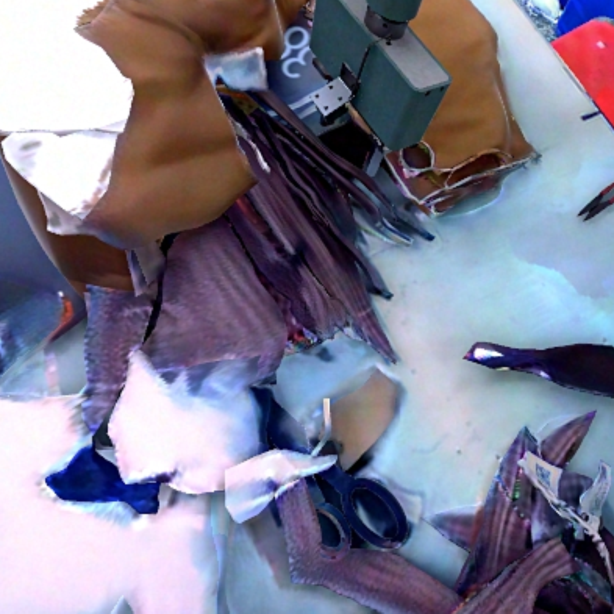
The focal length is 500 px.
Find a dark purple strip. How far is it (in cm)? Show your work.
Location: (594, 378)
Endpoints: (562, 385), (569, 345)
Span in the image = √((569 - 562)² + (385 - 345)²) = 41 px
True span ≈ 4.3 cm
Distance from the camera = focal length · true span / span in the image = 500 · 4.3 / 41 = 52.4 cm
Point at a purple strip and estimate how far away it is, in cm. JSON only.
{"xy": [517, 591], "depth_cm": 39.2}
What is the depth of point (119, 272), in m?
0.43
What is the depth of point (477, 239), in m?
0.58
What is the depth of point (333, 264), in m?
0.50
